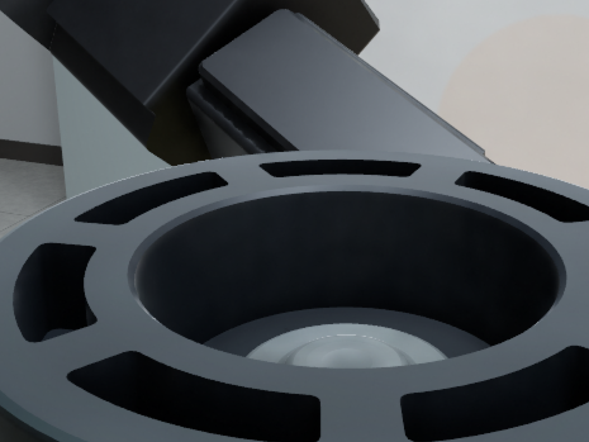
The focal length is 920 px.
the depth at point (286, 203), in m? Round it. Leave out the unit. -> 0.09
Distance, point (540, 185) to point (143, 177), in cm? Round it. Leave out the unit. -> 4
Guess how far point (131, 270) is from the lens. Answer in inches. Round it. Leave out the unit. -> 3
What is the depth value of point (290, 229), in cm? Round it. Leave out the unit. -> 9
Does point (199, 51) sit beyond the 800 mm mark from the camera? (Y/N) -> N
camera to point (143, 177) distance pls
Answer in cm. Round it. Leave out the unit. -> 9
